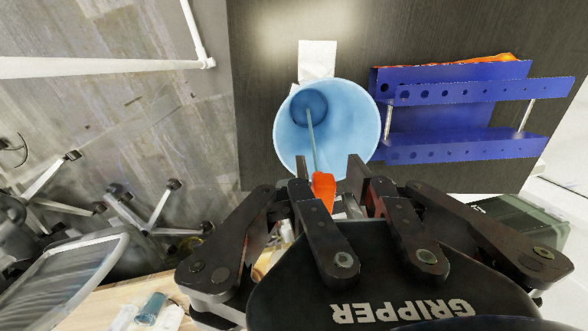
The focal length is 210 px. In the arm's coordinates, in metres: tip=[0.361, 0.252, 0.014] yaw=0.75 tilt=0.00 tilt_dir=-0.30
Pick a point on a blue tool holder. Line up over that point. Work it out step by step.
Blue tool holder: at (410, 129)
Spot straight below the gripper: (313, 139)
Error right in the image ≈ 0.158 m
Error up in the image ≈ -0.013 m (measured in the arm's xy plane; from this camera angle, the point appears above the landing spot)
Image right, in the arm's axes = (cos(yaw), sin(yaw)) = (cos(0.75), sin(0.75)) = (0.732, 0.682)
Image up, in the arm's axes = (-sin(yaw), cos(yaw)) = (-0.682, 0.732)
Move = error right × image right + error up × image up = 0.158 × (0.732, 0.682) + (-0.013) × (-0.682, 0.732) = (0.125, 0.098) m
New position = tip + move = (0.361, 0.252) + (0.125, 0.098) = (0.486, 0.350) m
Length of the move = √(0.125² + 0.098²) = 0.159 m
Lined up to begin with (within 0.02 m)? 0.159 ≥ 0.02, so no
